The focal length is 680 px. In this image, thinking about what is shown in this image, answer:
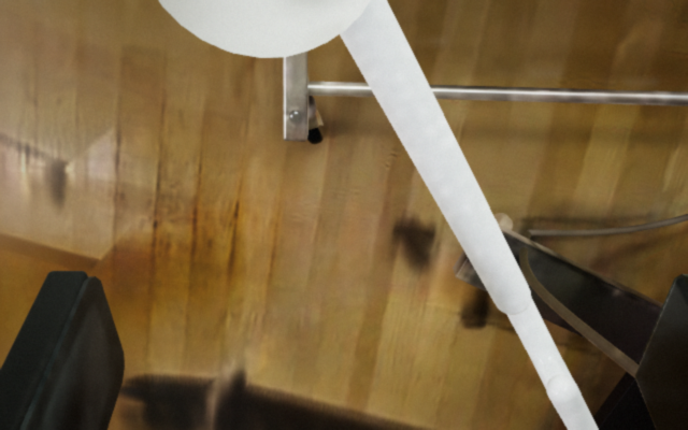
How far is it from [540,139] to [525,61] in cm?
9.9

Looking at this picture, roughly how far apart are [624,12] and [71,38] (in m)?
0.66

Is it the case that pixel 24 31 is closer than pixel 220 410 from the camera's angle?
Yes

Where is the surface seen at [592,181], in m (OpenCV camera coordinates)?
(0.318, -0.043, 0.872)

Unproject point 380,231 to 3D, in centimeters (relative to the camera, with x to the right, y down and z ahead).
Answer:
(4.7, 2.2, 89.7)

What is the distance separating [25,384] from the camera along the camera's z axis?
0.253 ft

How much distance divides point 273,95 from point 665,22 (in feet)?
1.56

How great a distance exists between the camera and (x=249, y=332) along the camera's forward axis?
948 mm

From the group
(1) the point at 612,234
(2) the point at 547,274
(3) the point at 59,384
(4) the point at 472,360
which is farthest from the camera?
(4) the point at 472,360

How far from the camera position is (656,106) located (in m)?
0.84

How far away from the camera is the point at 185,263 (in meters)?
0.92

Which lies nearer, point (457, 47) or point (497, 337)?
point (457, 47)

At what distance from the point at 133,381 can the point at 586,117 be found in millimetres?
711

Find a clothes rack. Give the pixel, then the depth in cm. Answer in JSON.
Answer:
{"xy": [509, 92], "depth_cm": 72.0}

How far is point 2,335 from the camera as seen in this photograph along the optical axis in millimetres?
953

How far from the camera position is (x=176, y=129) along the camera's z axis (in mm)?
855

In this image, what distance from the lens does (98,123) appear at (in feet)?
2.80

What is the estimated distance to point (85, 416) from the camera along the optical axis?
0.295ft
